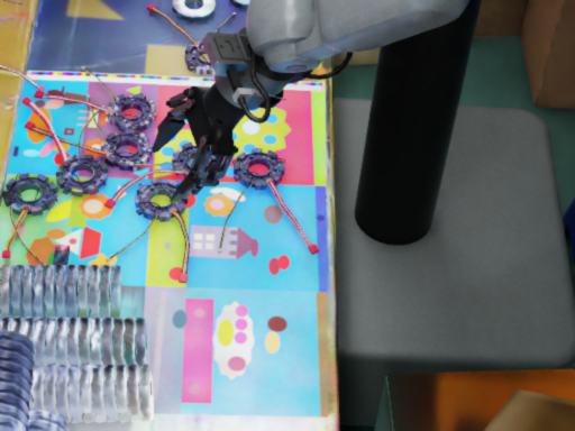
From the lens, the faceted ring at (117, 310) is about 5.2 ft away.
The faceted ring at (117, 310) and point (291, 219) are 0.9 ft apart.
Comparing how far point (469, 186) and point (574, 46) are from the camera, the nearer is point (469, 186).
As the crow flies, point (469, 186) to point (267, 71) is 3.2 ft.
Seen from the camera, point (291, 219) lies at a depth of 5.6 ft.
